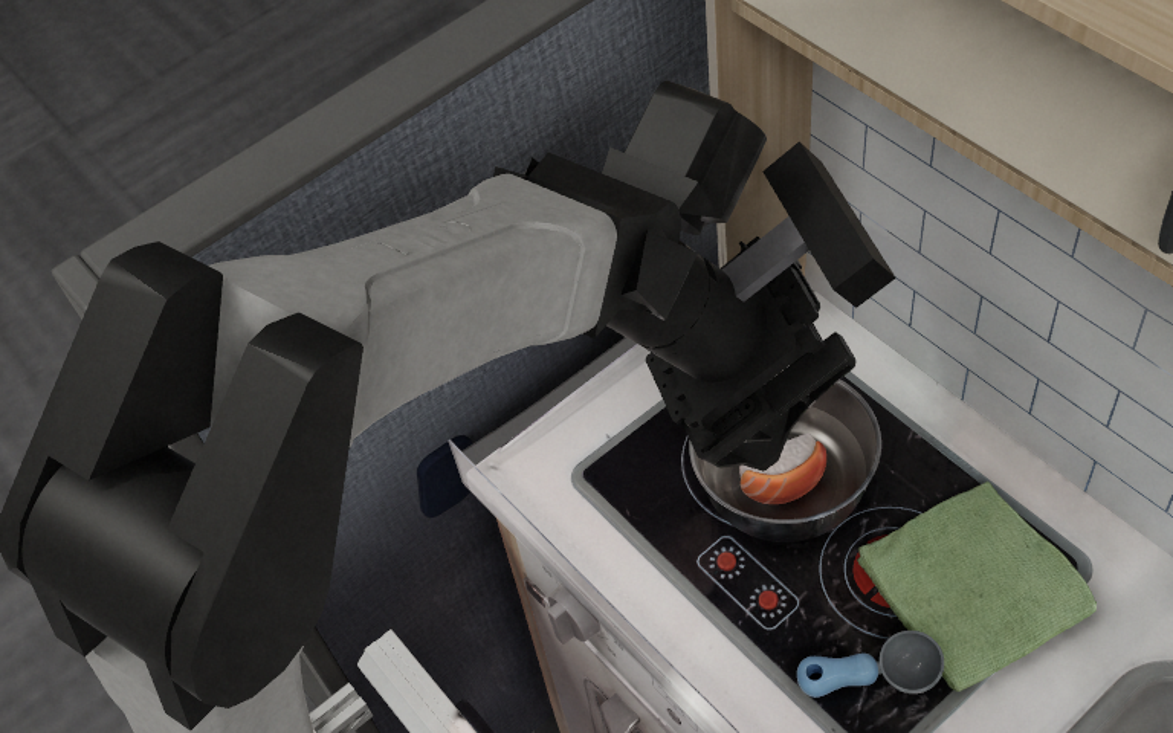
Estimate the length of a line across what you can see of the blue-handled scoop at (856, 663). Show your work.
True size: about 8.3 cm
Opposite edges: (798, 666), (943, 660)
Size in the image = sqrt((943 - 798)^2 + (666 - 660)^2) = 145 px
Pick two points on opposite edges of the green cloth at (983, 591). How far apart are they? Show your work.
True size: about 10.8 cm
Opposite edges: (931, 507), (1023, 656)
Size in the image = sqrt((1023 - 931)^2 + (656 - 507)^2) = 175 px
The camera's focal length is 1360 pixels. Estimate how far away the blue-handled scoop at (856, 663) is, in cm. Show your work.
Depth = focal length * true size / size in the image = 1360 * 8.3 / 145 = 77.8 cm
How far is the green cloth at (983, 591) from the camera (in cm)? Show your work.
Depth = focal length * true size / size in the image = 1360 * 10.8 / 175 = 83.9 cm
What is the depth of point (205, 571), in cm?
40.8
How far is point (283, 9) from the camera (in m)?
2.28
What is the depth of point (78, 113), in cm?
218.0
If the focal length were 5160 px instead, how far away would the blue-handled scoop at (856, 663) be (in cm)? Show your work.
Depth = focal length * true size / size in the image = 5160 * 8.3 / 145 = 295.4 cm
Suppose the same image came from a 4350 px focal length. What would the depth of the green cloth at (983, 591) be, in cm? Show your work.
Depth = focal length * true size / size in the image = 4350 * 10.8 / 175 = 268.5 cm
